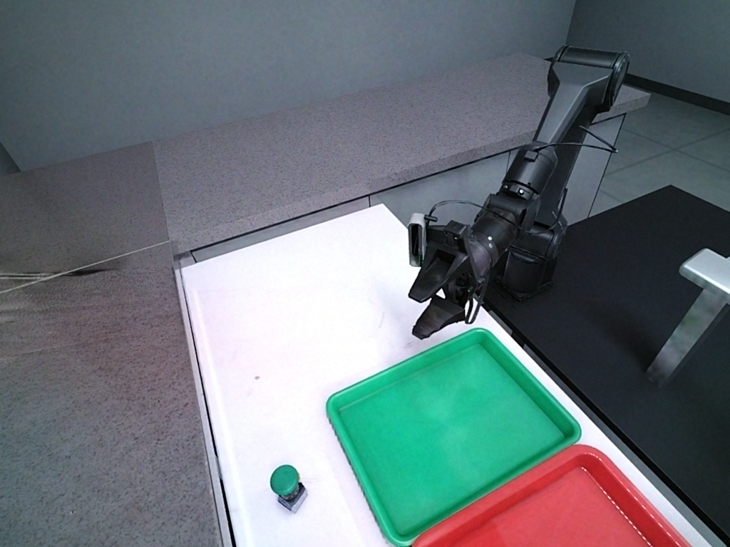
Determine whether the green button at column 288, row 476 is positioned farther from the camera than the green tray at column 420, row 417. no
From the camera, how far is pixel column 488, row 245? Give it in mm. Pixel column 488, row 245 sits about 510mm away.
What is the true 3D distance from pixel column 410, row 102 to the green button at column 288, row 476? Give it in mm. About 1242mm.
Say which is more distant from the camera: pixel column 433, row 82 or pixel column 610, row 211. Pixel column 433, row 82 is more distant.
